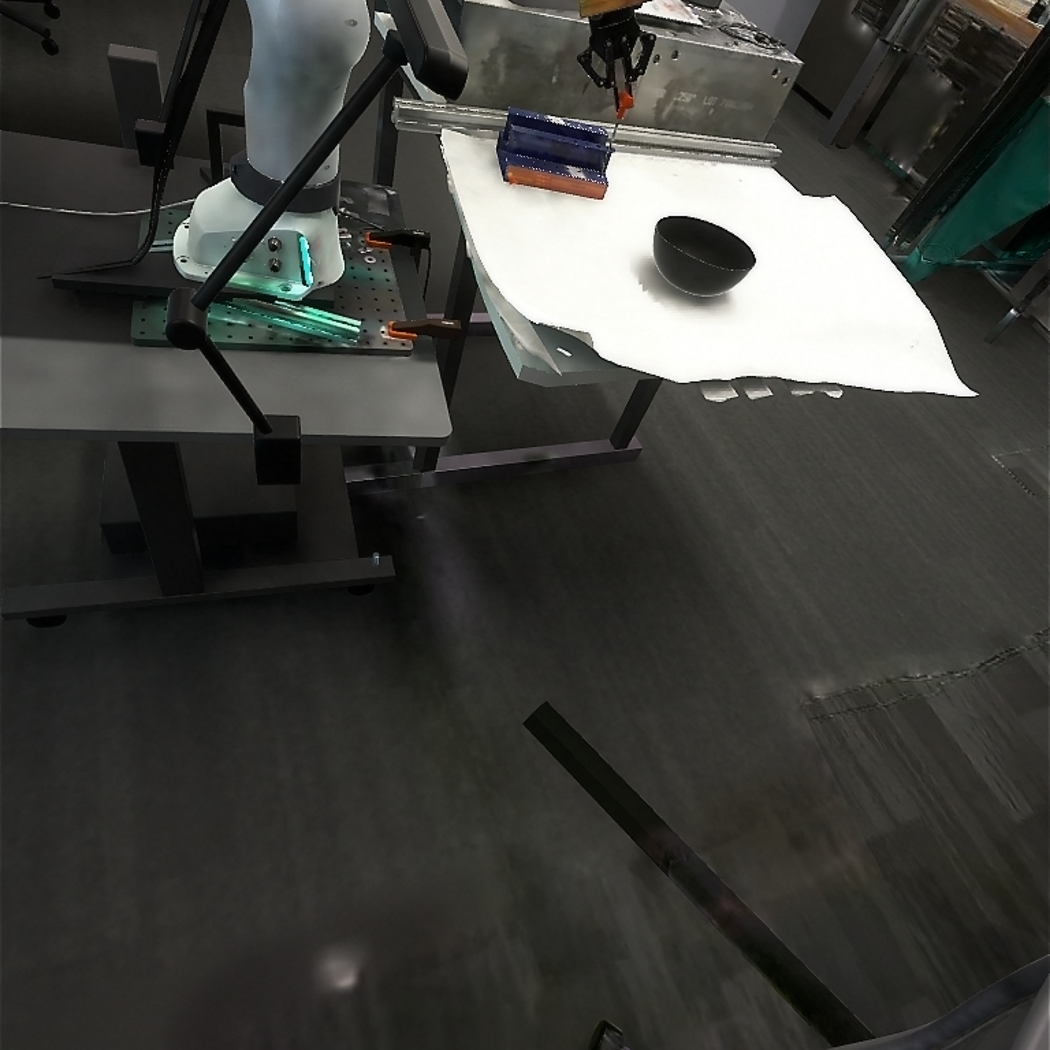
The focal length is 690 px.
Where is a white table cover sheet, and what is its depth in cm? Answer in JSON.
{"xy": [808, 263], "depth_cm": 131.8}
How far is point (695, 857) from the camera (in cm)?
145.1
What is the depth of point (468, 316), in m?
1.48
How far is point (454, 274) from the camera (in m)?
1.42
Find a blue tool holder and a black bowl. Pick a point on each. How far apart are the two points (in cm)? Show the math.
Blue tool holder: at (546, 159), depth ≈ 123.0 cm
Black bowl: at (696, 244), depth ≈ 118.5 cm
Offset in the image plane ≈ 30.9 cm
Depth offset = 123.0 − 118.5 = 4.5 cm
Straight-line distance = √(offset in the image plane² + depth offset²) = √(30.9² + 4.5²) = 31.2 cm
